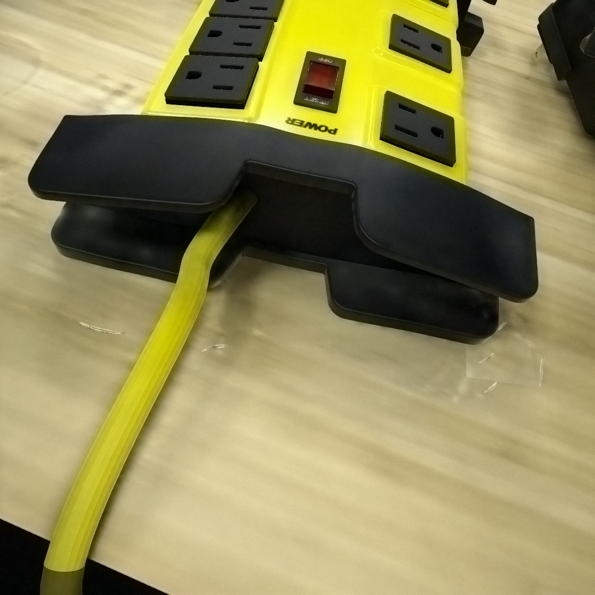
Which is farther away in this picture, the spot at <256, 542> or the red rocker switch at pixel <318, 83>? red rocker switch at pixel <318, 83>
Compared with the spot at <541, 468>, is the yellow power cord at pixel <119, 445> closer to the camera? yep
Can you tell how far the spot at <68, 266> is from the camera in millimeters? 166
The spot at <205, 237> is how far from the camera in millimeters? 148
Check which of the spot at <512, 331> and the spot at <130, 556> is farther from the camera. spot at <512, 331>
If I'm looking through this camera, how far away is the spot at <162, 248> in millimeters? 167
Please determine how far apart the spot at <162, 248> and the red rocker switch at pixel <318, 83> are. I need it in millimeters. 80
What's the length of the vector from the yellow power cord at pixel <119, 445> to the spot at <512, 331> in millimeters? 140
